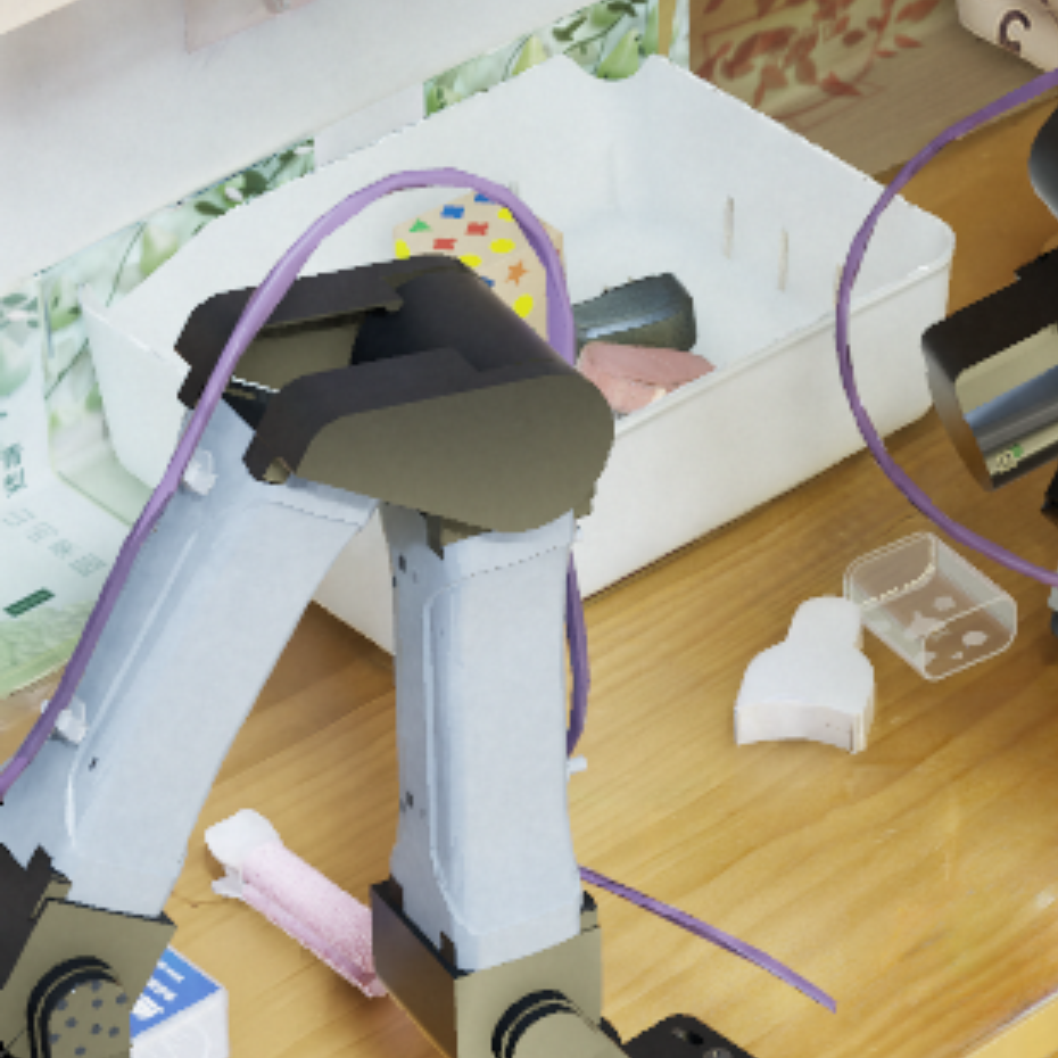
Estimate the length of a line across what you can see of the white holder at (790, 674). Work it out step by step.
Physical size ≈ 5.4 cm
Edge pixels: (747, 666), (873, 678)
Size in the image = √((873 − 747)² + (678 − 666)²) = 127 px
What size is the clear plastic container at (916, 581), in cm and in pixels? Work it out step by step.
Physical size ≈ 6.8 cm
Edge pixels: (869, 553), (989, 655)
Size in the image = √((989 − 869)² + (655 − 553)²) = 157 px
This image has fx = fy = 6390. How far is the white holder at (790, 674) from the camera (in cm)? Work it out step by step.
Distance = focal length × physical size ÷ size in the image = 6390 × 5.4 ÷ 127 = 271.7 cm
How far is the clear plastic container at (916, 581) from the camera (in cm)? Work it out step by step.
Distance = focal length × physical size ÷ size in the image = 6390 × 6.8 ÷ 157 = 276.8 cm
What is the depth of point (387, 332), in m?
2.23
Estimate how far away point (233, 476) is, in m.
2.18
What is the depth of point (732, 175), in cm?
295.5
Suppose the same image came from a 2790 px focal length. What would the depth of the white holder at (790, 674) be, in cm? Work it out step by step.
Distance = focal length × physical size ÷ size in the image = 2790 × 5.4 ÷ 127 = 118.6 cm
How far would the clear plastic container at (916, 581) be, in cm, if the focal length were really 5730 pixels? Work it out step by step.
Distance = focal length × physical size ÷ size in the image = 5730 × 6.8 ÷ 157 = 248.2 cm
